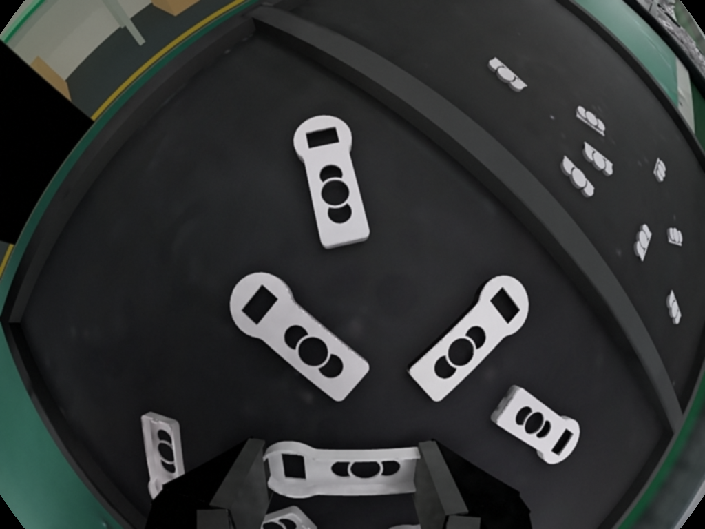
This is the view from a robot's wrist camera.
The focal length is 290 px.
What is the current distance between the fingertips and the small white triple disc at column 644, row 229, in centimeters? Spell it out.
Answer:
twenty-one centimetres
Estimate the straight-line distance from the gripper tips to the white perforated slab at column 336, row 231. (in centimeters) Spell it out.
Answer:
nine centimetres
